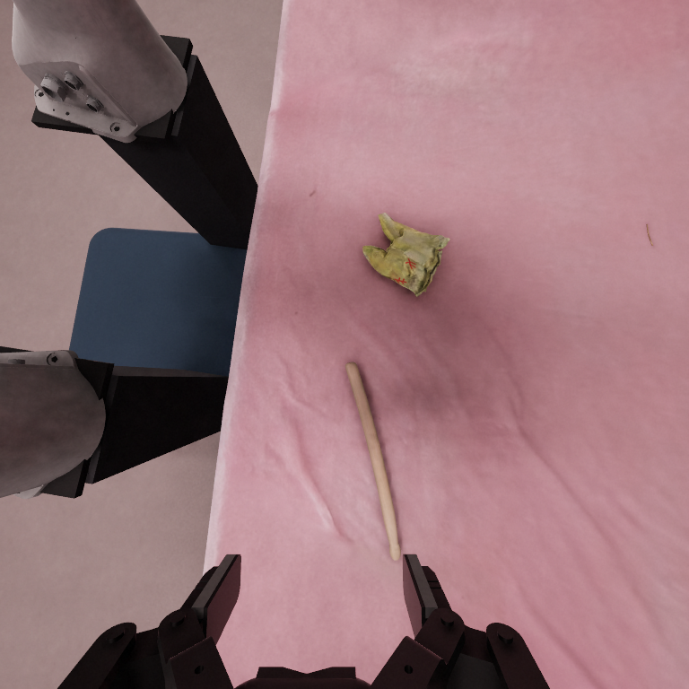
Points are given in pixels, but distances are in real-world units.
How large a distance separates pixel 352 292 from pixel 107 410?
36.2cm

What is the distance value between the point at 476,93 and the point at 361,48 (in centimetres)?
19.0

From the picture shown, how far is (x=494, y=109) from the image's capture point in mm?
419

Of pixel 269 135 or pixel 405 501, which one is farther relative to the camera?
pixel 269 135

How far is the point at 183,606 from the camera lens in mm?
118

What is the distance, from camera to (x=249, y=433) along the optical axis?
36.7 cm

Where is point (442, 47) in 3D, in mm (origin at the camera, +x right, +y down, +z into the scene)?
(150, -455, 433)

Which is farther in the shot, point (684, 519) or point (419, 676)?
point (684, 519)

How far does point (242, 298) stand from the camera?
1.278 feet

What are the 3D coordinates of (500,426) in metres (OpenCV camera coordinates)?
(0.201, 0.106, 0.364)

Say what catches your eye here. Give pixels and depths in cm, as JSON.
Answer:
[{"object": "wooden stick", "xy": [353, 370], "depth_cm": 36.0}, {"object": "crumpled green wrapper", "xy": [414, 251], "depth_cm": 36.0}]

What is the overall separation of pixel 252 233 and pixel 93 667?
408 mm

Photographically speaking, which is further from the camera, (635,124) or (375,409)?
(635,124)

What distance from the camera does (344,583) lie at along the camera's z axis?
34.4cm

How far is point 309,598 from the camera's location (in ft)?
1.12

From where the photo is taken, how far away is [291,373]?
0.38 meters

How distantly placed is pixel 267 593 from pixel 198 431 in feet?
1.22

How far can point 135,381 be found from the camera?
16.16 inches
